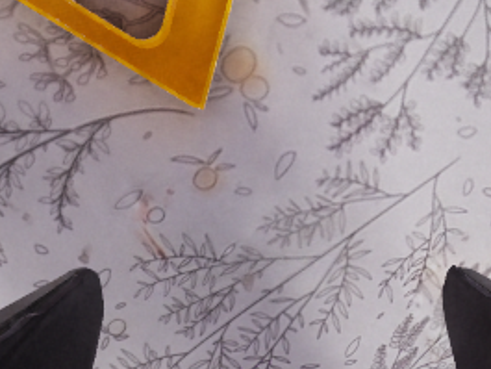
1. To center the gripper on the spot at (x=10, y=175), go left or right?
Left.
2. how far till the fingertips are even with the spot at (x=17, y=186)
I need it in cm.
6.6 centimeters.
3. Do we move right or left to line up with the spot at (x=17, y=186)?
Left.
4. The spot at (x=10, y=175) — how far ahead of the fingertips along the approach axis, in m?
0.069 meters.
